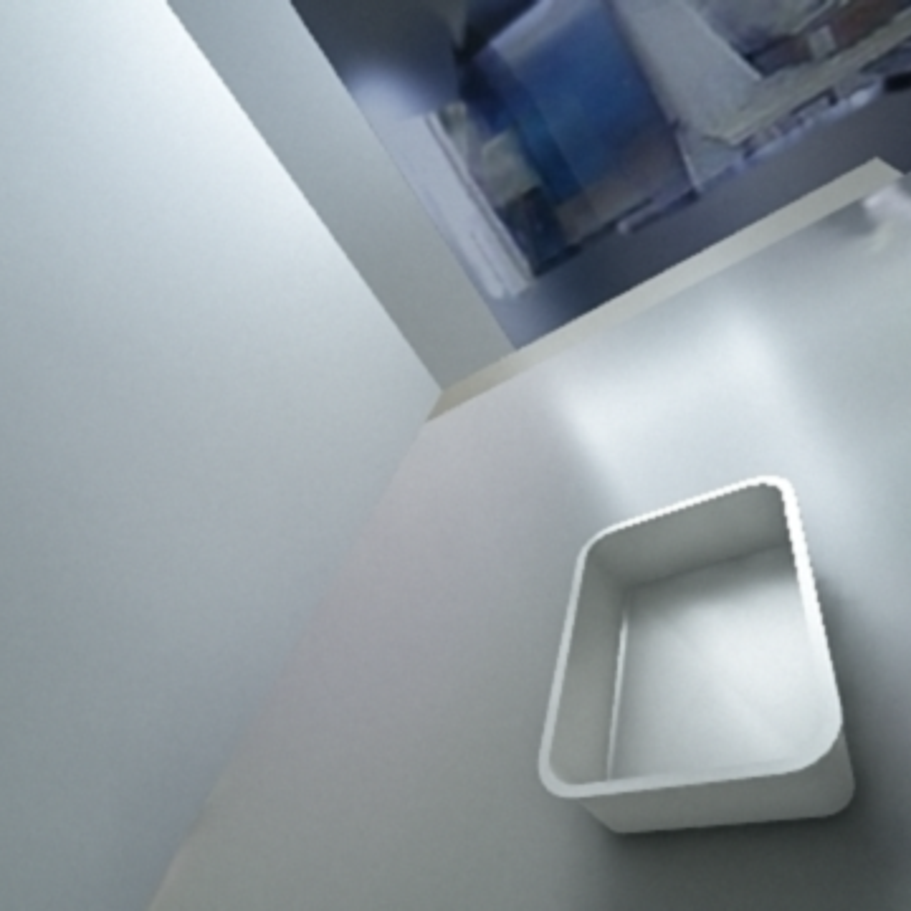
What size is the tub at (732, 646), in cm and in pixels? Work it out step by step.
Real span ≈ 13.4 cm
Edge pixels: (551, 687), (827, 641)
Span in pixels = √((827 − 551)² + (687 − 641)²) = 280 px
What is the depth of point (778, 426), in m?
0.509
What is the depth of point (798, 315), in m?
0.633
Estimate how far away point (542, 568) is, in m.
0.542
